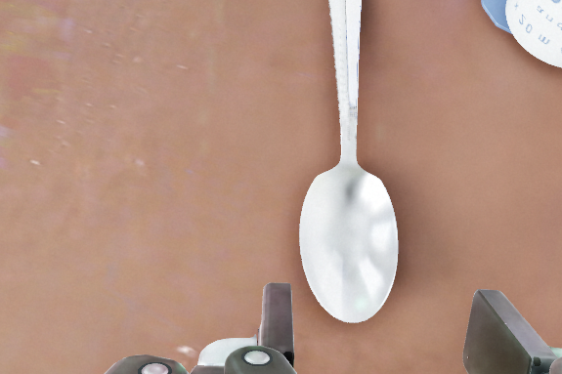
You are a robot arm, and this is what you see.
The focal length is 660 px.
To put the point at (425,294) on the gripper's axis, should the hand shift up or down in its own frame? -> It's down in the gripper's frame.
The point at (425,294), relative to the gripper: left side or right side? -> I'm going with right.
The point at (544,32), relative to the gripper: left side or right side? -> I'm going with right.
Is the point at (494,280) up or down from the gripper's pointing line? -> It's down.
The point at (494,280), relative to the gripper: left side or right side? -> I'm going with right.
